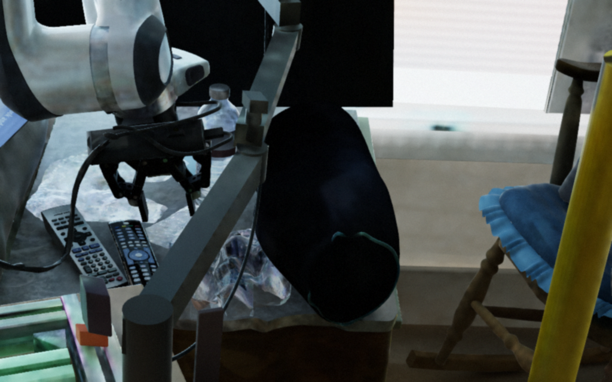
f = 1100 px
In this image, the depth of the dark bolster seen at (x=326, y=153) is roughly 1.5 meters.
Along the camera's viewing axis, the rocking chair seen at (x=428, y=359) is 2.2 meters out.
Out of the spot at (x=290, y=175) and the spot at (x=388, y=372), the one further from the camera is the spot at (x=388, y=372).
The depth at the spot at (x=508, y=353) is 2.3 meters.
